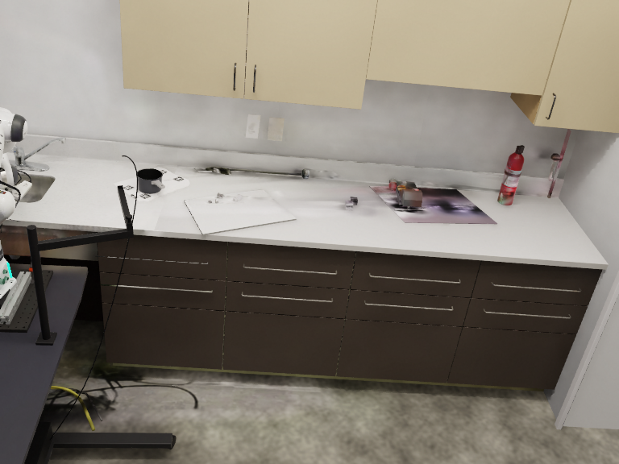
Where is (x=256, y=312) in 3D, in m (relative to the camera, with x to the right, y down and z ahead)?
(-0.238, 0.362, 2.922)

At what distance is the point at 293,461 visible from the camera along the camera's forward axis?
279.7cm

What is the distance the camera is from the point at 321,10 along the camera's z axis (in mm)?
2502

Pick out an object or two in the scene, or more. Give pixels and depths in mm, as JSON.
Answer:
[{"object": "black pot", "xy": [146, 178], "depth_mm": 2986}, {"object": "white board", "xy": [260, 213], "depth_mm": 2864}, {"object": "flat rectangular panel", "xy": [434, 205], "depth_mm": 3111}]

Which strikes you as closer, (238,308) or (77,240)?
(77,240)

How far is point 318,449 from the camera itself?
2.871 m

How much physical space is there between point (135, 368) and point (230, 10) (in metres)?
1.764

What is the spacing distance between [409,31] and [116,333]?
1841mm

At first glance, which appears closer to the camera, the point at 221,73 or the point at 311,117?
the point at 221,73

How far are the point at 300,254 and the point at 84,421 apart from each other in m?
1.218

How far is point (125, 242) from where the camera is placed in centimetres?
272.0

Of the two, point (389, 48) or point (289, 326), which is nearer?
point (389, 48)

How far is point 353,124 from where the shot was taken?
311.7 centimetres

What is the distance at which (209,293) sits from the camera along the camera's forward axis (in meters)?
2.864

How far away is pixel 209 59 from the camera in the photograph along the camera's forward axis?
2591 mm

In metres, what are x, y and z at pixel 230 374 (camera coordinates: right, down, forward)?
(-0.394, 0.710, 3.211)

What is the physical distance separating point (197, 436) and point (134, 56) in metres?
1.641

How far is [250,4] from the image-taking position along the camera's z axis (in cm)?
248.6
